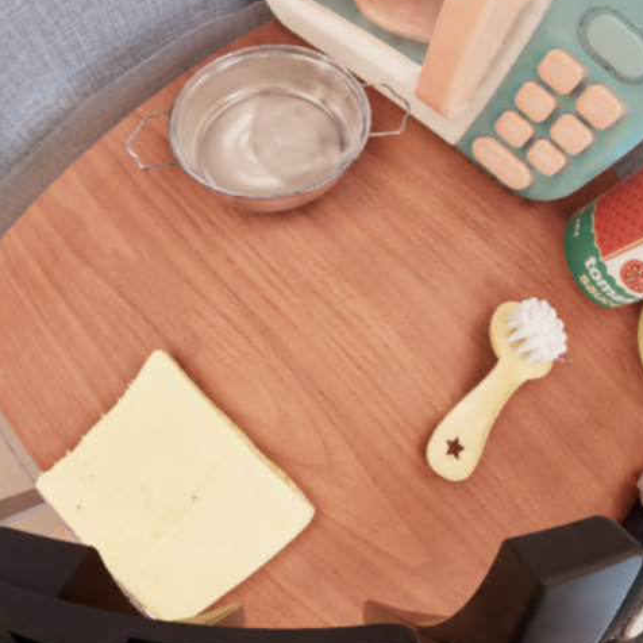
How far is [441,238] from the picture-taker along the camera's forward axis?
0.20m

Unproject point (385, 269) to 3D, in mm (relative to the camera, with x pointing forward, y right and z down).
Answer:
(197, 32, -26)

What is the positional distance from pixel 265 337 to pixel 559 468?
17.4 centimetres

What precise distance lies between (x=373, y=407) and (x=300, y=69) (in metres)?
0.18

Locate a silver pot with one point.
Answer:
(245, 142)

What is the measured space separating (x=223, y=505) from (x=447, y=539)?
0.11 m

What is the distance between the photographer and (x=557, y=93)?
132 mm

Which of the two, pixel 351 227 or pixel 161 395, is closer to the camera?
pixel 161 395

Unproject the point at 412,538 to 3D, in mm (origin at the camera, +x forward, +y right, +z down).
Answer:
(175, 45, 107)

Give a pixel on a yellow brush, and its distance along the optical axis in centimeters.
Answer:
(513, 323), 17.3 centimeters

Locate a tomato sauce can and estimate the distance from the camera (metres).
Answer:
(634, 230), 0.147 metres

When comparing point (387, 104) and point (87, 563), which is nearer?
point (87, 563)

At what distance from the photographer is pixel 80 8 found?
0.16 metres

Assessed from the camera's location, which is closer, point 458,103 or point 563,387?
point 458,103

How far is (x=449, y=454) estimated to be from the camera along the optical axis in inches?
7.02

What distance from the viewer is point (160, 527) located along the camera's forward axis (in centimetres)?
15.9

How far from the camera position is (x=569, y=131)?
5.53 inches

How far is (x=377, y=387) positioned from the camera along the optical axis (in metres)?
0.19

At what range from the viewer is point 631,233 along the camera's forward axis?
0.15 metres

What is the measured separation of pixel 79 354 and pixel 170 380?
0.188ft

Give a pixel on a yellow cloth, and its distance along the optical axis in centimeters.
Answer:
(211,482), 16.5 centimeters
